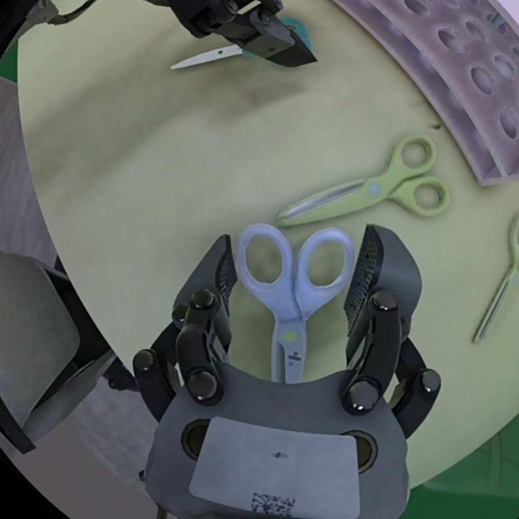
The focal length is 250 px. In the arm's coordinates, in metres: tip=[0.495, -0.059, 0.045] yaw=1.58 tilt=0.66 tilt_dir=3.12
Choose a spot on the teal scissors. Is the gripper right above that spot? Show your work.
Teal scissors: pixel (224, 52)
Where the gripper would land: (295, 234)
Gap right in the image ~ -0.063 m
Gap up in the image ~ 0.147 m
Image right, in the arm's axes = (cos(yaw), sin(yaw)) = (cos(1.58), sin(1.58)) = (-0.009, 1.000)
Image up, in the arm's axes = (-sin(yaw), cos(yaw)) = (-1.000, -0.009)
Move = gap right * image right + gap up * image up = -0.063 * (-0.009, 1.000) + 0.147 * (-1.000, -0.009) = (-0.146, -0.064) m
Goal = tip + move = (0.495, -0.059) + (-0.146, -0.064) = (0.349, -0.123) m
Length of the move = sqrt((-0.146)**2 + (-0.064)**2) = 0.159 m
Lined up (within 0.02 m)? 0.159 >= 0.02, so no
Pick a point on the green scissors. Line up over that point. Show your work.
Green scissors: pixel (334, 205)
Where the gripper would land: (295, 234)
Gap right in the image ~ 0.026 m
Gap up in the image ~ 0.022 m
Image right, in the arm's axes = (cos(yaw), sin(yaw)) = (cos(1.58), sin(1.58)) = (-0.009, 1.000)
Image up, in the arm's axes = (-sin(yaw), cos(yaw)) = (-1.000, -0.009)
Move = gap right * image right + gap up * image up = 0.026 * (-0.009, 1.000) + 0.022 * (-1.000, -0.009) = (-0.022, 0.026) m
Goal = tip + move = (0.495, -0.059) + (-0.022, 0.026) = (0.473, -0.033) m
Length of the move = sqrt((-0.022)**2 + 0.026**2) = 0.034 m
Lined up before moving (within 0.02 m)? 0.034 >= 0.02, so no
